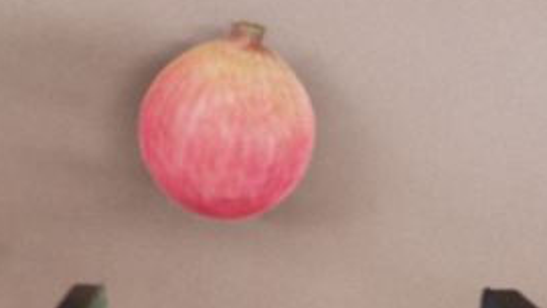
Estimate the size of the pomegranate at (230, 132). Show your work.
True span ≈ 7.3 cm
Edge pixels: (178, 58), (279, 202)
Apparent span = √((279 − 178)² + (202 − 58)²) = 176 px
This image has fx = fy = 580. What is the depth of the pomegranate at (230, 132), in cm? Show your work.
Depth = focal length × true span ÷ apparent span = 580 × 7.3 ÷ 176 = 24.1 cm
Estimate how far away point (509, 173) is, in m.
0.301
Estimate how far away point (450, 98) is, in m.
0.292
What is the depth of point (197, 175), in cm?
22.7
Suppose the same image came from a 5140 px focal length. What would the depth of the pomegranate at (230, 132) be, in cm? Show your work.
Depth = focal length × true span ÷ apparent span = 5140 × 7.3 ÷ 176 = 213.2 cm
